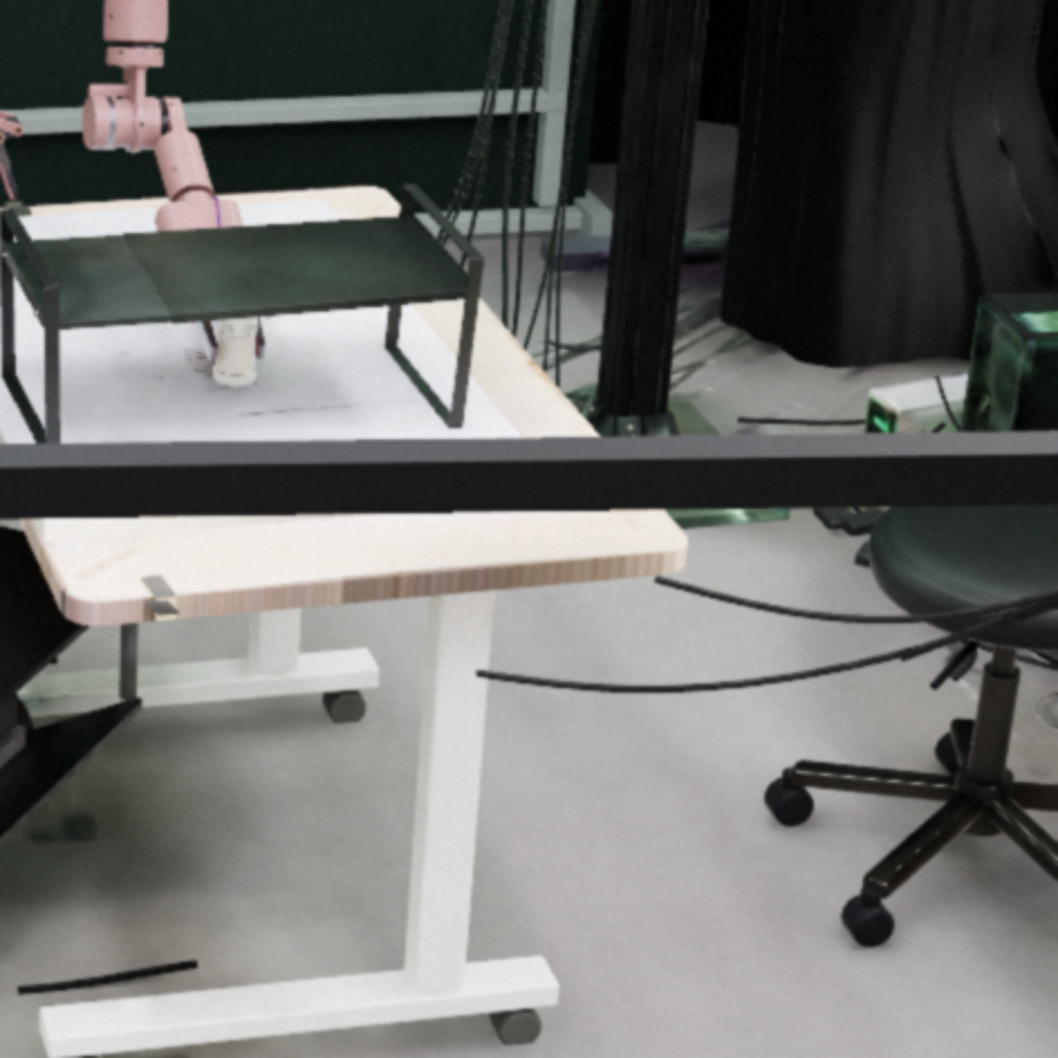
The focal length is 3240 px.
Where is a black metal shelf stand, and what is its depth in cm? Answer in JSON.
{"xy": [189, 294], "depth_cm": 312.4}
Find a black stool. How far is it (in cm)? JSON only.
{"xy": [985, 796], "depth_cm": 367.1}
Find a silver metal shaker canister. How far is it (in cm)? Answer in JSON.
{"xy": [238, 368], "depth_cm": 328.1}
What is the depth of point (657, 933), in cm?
360.2
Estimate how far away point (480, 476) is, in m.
2.26
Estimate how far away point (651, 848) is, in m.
3.76
